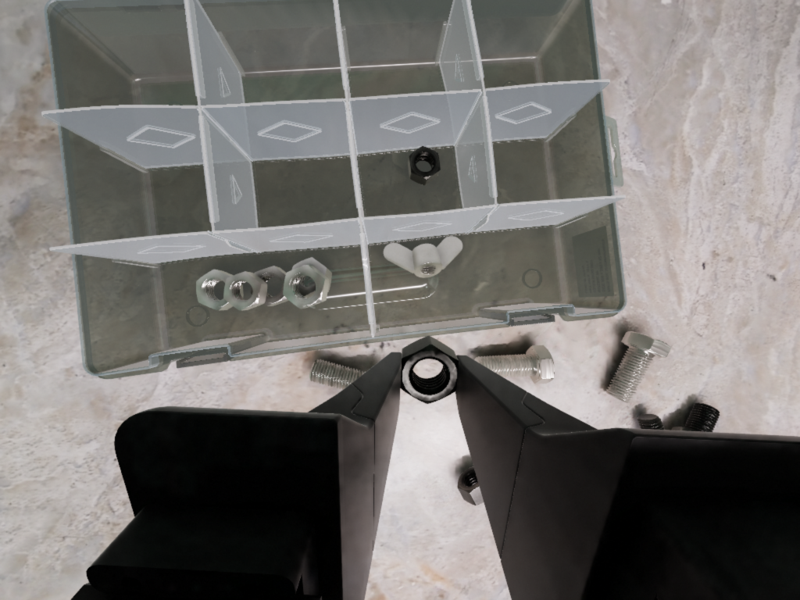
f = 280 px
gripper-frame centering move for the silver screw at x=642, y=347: right by 15.7 cm and down by 3.0 cm
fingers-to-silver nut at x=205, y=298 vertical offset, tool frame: up by 0.6 cm
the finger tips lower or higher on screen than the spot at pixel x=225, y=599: higher
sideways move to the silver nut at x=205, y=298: left by 13.6 cm
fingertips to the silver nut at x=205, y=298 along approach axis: 7.2 cm
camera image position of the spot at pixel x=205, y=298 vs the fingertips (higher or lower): higher
